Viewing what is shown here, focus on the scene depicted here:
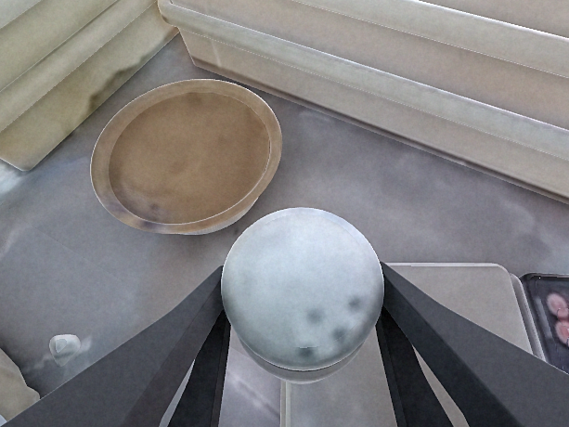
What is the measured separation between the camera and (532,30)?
194 mm

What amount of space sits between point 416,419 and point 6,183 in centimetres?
40.0

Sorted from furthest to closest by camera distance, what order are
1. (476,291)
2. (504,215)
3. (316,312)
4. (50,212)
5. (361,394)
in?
(50,212)
(504,215)
(476,291)
(361,394)
(316,312)

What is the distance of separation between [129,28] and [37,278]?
26.5 centimetres

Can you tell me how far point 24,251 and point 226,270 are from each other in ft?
0.954

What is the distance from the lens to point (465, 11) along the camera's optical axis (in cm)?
21.0

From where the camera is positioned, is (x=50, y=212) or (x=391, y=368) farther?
(x=50, y=212)

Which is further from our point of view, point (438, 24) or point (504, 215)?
point (504, 215)

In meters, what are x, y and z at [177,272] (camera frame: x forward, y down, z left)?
(0.277, 0.049, 0.089)

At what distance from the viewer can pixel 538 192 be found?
0.956 ft

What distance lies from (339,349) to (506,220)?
269 millimetres

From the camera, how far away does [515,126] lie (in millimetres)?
238

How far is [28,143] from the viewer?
1.032ft

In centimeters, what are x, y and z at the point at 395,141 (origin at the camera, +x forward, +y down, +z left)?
(33.2, -7.1, -11.0)

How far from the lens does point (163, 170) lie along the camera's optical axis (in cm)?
27.5

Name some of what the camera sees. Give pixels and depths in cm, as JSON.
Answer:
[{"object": "brown bowl", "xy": [270, 122], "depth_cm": 27.5}]

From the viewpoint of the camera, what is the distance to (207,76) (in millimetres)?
386

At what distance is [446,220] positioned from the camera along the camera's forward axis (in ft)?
0.950
